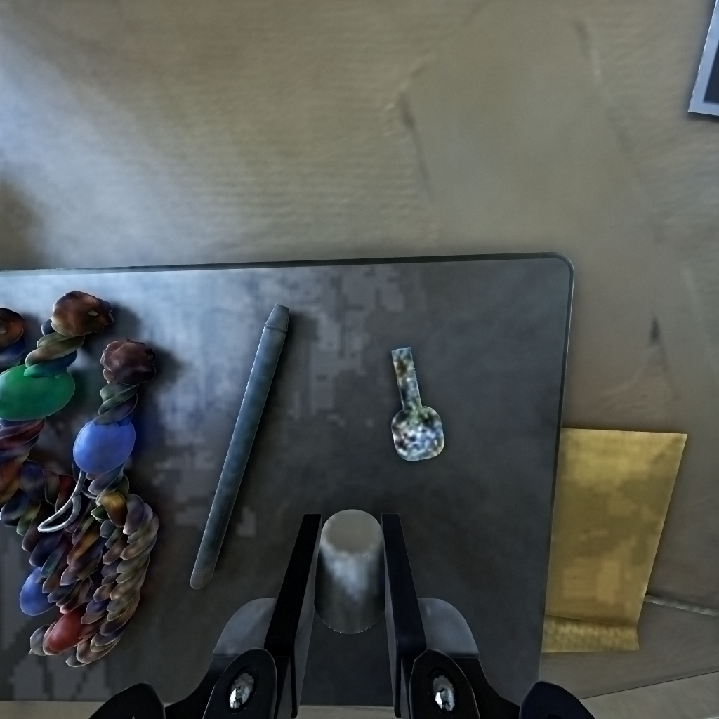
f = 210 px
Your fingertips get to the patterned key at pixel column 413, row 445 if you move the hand three centimetres to the right, three centimetres up and one centimetre forward.
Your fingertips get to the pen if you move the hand five centimetres to the left, four centimetres up and one centimetre forward.
